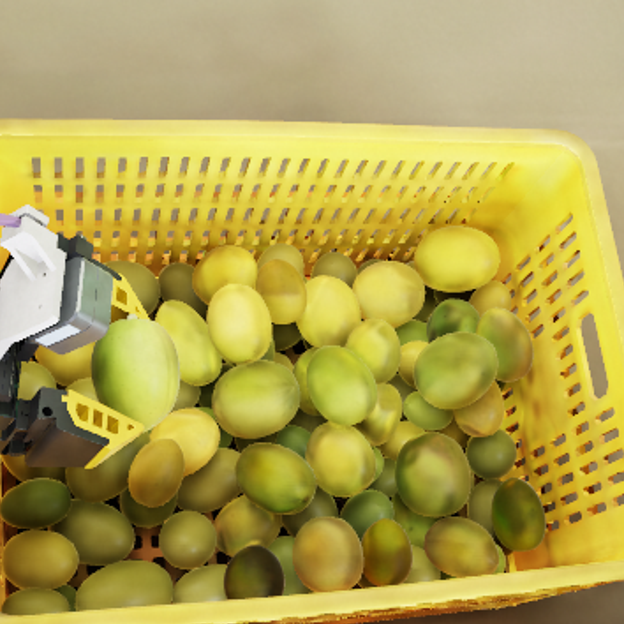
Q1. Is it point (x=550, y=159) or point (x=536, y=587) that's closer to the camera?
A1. point (x=536, y=587)

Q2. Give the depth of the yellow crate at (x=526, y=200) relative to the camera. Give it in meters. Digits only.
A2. 0.865

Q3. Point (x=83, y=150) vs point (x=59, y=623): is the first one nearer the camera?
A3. Nope

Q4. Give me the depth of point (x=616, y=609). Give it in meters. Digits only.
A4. 0.925

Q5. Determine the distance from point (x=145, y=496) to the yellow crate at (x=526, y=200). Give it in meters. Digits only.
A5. 0.411

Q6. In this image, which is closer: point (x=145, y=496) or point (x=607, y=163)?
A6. point (x=145, y=496)

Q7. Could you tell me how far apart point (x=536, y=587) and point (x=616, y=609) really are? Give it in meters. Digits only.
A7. 0.326

